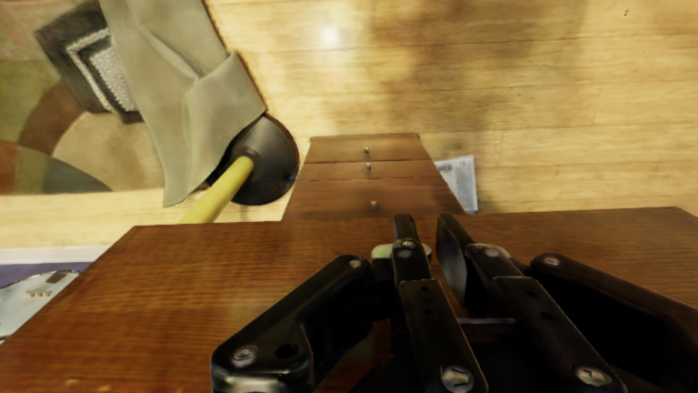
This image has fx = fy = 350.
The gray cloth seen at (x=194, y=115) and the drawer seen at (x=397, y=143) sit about 0.607 m from each other.
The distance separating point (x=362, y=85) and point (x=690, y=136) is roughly 1.135 m.
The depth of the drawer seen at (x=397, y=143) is 1.090 m.
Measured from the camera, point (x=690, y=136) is 1.184 m away.
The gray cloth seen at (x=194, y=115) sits 0.998 m from the camera.
